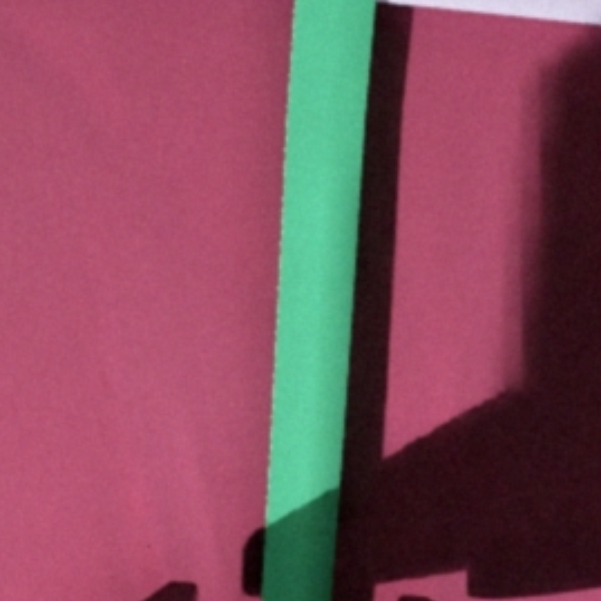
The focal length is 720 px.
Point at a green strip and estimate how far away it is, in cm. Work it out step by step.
Pixel: (325, 23)
Endpoints: (277, 310), (350, 315)
Size in pixels = √((350 − 277)² + (315 − 310)²) = 73 px
Actual size ≈ 1.0 cm
Distance from the camera = focal length × actual size ÷ size in pixels = 720 × 1.0 ÷ 73 = 9.9 cm
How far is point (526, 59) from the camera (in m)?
0.097
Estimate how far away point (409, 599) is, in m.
0.099
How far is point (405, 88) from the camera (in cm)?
9.8
